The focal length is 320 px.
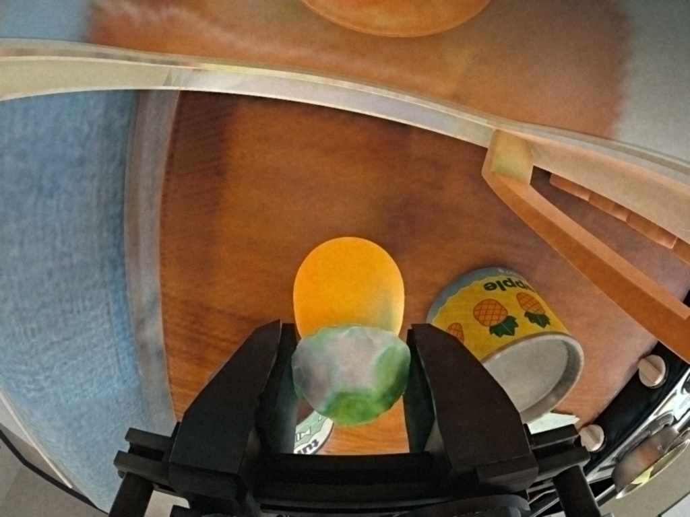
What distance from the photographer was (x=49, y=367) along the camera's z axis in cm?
12.6

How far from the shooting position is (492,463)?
0.042 m

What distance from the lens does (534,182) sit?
0.133 meters

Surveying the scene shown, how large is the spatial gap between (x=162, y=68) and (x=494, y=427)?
0.126 meters

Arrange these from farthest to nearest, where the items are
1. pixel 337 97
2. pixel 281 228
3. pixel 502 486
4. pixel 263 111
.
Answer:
pixel 281 228
pixel 263 111
pixel 337 97
pixel 502 486

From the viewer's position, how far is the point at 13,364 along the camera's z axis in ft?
0.328

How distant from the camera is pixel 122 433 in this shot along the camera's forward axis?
0.213 m

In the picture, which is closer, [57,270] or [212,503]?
[212,503]

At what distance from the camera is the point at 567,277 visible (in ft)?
0.514

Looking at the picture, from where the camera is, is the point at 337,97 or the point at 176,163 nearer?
the point at 337,97

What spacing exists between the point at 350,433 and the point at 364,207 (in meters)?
0.171

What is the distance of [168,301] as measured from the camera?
164 millimetres

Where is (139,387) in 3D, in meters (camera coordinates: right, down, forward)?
(-0.185, 0.116, 0.233)

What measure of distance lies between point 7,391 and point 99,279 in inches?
3.93

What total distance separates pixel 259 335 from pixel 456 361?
0.048 meters

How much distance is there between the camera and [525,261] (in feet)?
0.499

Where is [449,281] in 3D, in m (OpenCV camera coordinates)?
(0.053, 0.011, 0.157)
